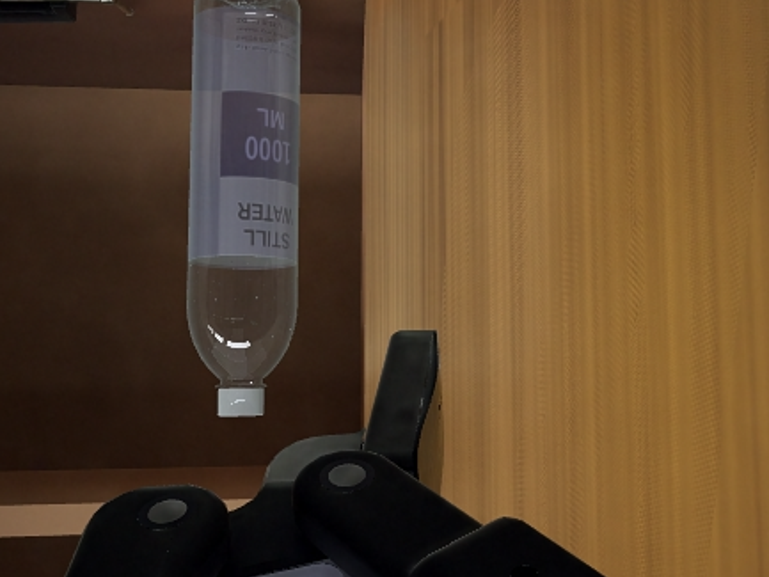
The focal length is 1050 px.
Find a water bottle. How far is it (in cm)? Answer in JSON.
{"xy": [226, 292], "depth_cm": 66.6}
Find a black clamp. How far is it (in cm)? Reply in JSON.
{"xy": [57, 6], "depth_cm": 68.7}
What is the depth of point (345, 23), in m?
0.796
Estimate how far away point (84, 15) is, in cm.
77.1
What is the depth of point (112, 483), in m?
0.758
